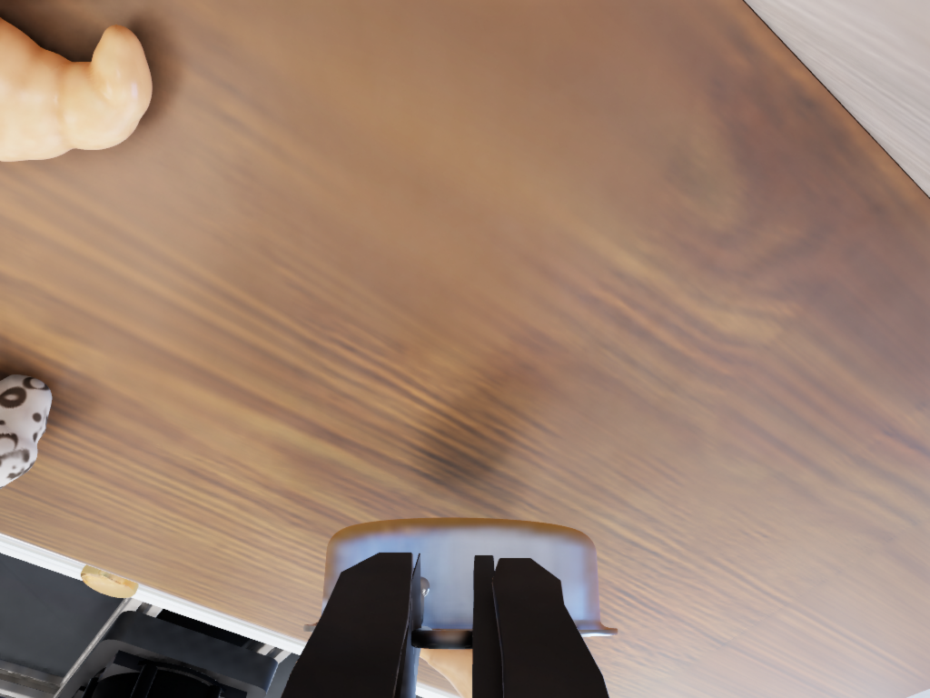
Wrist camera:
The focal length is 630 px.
How far must I push the gripper forward so the fingertips line up with the croissant at x=62, y=101? Use a full sentence. -> Ignoring sideways offset, the croissant at x=62, y=101 is ahead of the fingertips along the gripper's pointing direction by 7.2 cm.
From the wrist cam's point of view, where is the croissant at x=62, y=101 relative to the gripper's aim, horizontally and vertically? Use a full sentence. -> In the plane perpendicular to the gripper's axis, the tool must move to align with the croissant at x=62, y=101 by 9.5 cm left and 8.7 cm up.
